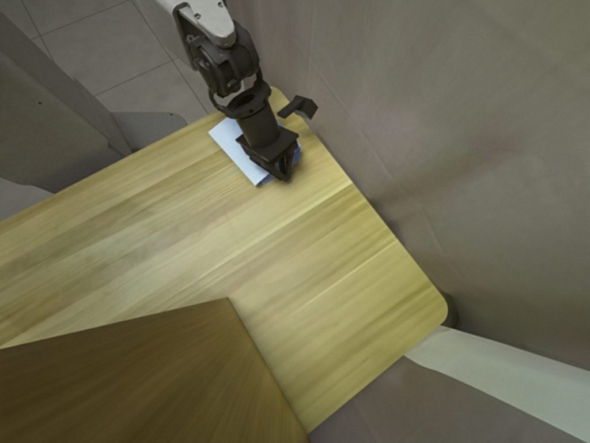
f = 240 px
What distance separates the surface at 22,335 from the camera?
[A] 407 mm
[B] 259 mm
A
the depth at the surface at 249,268?
[A] 83 mm
[B] 255 mm
[C] 146 mm
[D] 446 mm
D
Given the surface at 76,135 and the surface at 124,336, return the one farther from the camera.
[A] the surface at 124,336
[B] the surface at 76,135
B
I want to know how far the surface at 273,345 is from the camera.
[A] 414 mm
[B] 910 mm
A
depth of the surface at 67,192
[A] 1021 mm
[B] 473 mm
[C] 102 mm
[D] 220 mm
B
Find the depth of the surface at 292,281.
[A] 443 mm
[B] 232 mm
[C] 1608 mm
[D] 844 mm
A
